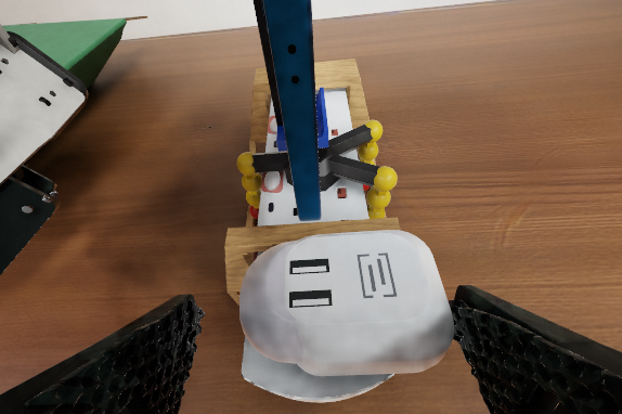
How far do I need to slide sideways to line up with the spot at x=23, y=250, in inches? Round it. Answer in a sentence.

The left/right displacement of the spot at x=23, y=250 relative to the tool tip is 10 inches left.

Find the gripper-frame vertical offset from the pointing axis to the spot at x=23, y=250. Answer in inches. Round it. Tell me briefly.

It's 2 inches down in the gripper's frame.

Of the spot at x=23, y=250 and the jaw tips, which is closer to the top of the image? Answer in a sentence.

The spot at x=23, y=250 is nearer the top of the image than the jaw tips.

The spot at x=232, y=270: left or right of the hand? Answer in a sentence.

Horizontally, the spot at x=232, y=270 is offset from the gripper to the left.

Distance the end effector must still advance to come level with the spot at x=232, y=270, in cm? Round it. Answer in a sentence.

The forward distance from the fingertips along the gripper's axis to the spot at x=232, y=270 is 4 centimeters.

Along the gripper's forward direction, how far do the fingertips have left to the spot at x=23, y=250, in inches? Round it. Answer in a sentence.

Along the tool axis, the spot at x=23, y=250 sits beyond the tool tip by 5 inches.

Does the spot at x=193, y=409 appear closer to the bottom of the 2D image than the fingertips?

Yes.

